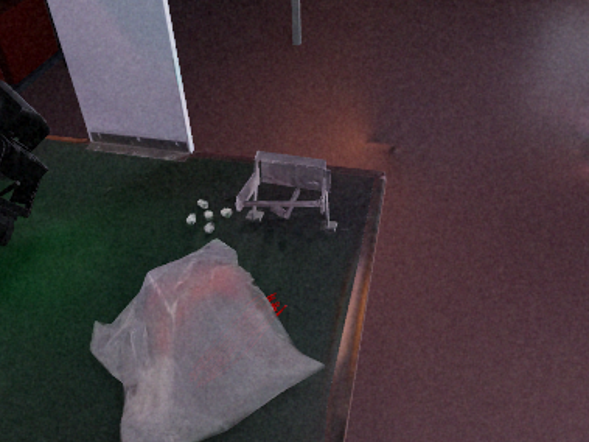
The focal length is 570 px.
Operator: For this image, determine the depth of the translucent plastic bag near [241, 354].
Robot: Around 72.6 centimeters.
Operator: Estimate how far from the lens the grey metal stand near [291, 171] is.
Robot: Around 89.9 centimeters.
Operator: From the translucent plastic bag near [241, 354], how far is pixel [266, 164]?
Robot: Around 30.9 centimeters.
